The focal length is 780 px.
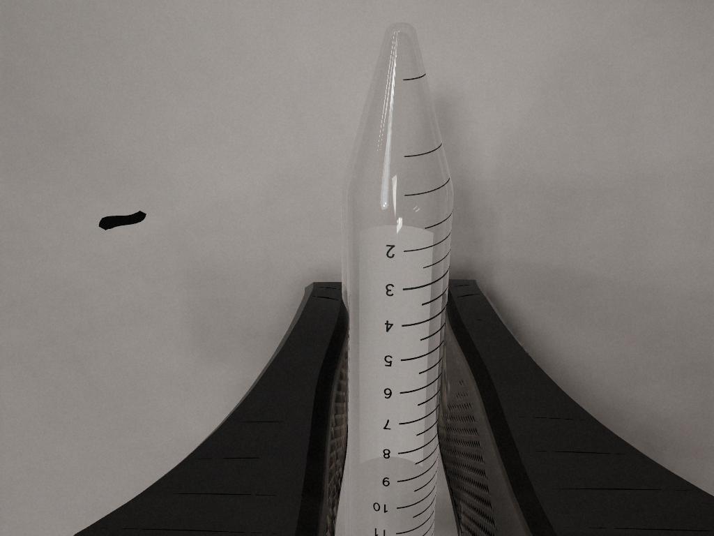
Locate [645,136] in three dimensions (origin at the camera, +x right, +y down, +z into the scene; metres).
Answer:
(0.048, -0.022, 0.130)

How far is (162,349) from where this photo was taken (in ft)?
0.506

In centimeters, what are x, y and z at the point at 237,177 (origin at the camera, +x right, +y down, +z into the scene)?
(-2.1, -1.6, 13.4)

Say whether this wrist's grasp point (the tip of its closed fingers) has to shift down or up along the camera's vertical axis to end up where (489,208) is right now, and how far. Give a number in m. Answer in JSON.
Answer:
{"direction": "up", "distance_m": 0.022}

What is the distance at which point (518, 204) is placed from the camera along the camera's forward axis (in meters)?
0.137

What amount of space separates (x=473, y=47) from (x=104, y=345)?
0.297 feet

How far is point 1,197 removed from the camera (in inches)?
5.39

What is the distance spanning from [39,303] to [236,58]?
0.207ft

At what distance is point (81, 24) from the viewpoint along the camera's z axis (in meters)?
0.121

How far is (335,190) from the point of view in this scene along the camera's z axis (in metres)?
0.135

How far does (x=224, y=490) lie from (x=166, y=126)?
7.3cm

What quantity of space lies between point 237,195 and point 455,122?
0.040m

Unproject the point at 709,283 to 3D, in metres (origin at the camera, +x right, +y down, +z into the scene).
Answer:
(0.066, 0.003, 0.145)

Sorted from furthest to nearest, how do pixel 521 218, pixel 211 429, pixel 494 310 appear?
pixel 211 429
pixel 521 218
pixel 494 310

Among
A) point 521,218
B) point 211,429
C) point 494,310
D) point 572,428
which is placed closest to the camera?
point 572,428

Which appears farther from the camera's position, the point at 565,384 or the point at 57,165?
the point at 565,384

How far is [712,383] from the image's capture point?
0.158m

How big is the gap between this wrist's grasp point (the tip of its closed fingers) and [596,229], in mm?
41

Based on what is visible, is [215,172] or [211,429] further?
[211,429]

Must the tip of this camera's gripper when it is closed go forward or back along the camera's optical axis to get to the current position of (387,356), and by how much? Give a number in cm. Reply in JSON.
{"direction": "back", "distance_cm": 1.8}

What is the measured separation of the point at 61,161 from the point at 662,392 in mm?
124

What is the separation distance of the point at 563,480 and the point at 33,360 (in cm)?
11.7

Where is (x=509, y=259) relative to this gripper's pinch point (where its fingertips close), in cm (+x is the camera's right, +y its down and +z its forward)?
(2.2, -1.3, 0.8)

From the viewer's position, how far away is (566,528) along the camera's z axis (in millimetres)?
66

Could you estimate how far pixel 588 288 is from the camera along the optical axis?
14.6cm

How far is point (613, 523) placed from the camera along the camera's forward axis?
0.221ft
